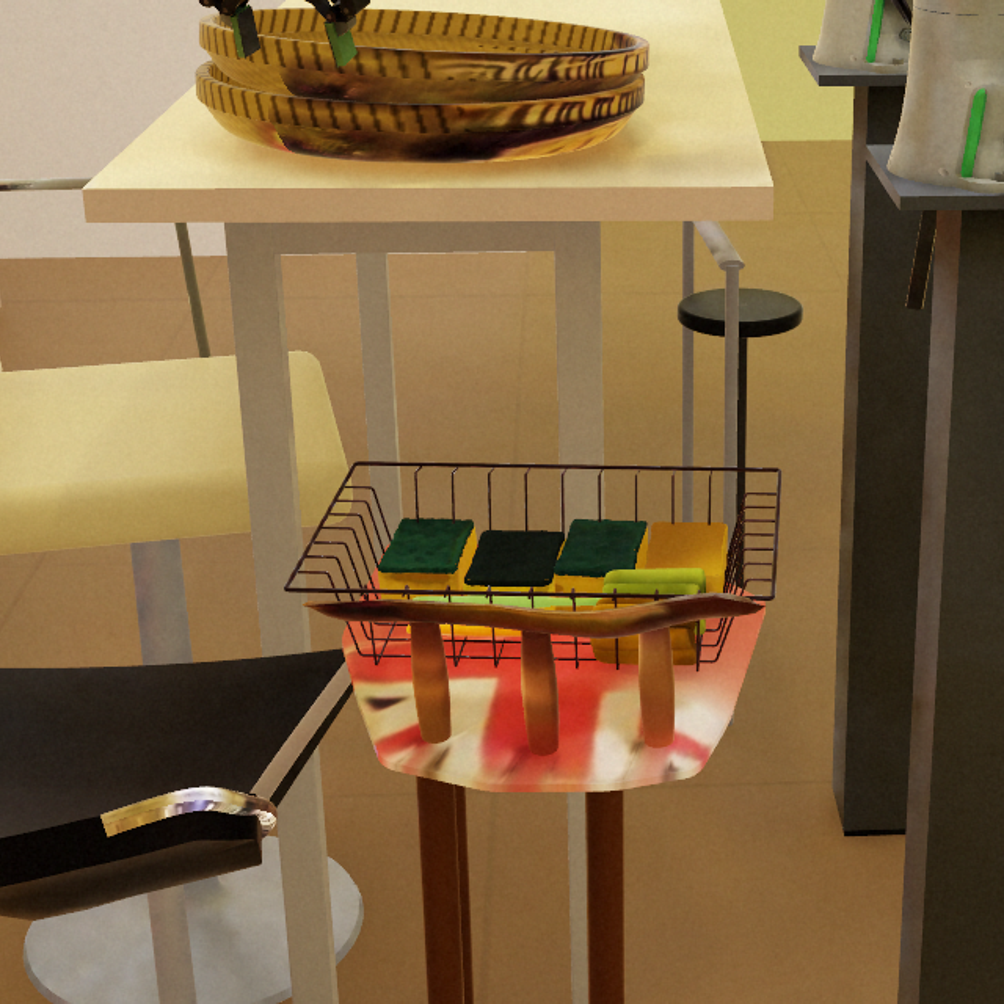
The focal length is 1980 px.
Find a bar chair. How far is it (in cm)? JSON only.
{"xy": [443, 706], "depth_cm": 141.3}
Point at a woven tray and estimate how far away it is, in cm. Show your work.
Pixel: (451, 140)
Endpoints: (207, 108), (627, 122)
Span in the image = sqrt((627 - 207)^2 + (122 - 108)^2) = 420 px
Physical span: about 37.9 cm
Depth = focal length * physical span / span in the image = 1980 * 37.9 / 420 = 178.7 cm
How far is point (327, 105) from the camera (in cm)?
170.6
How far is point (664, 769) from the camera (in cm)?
141.0
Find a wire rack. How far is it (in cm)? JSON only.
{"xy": [775, 540], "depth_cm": 156.7}
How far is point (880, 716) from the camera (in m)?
2.518
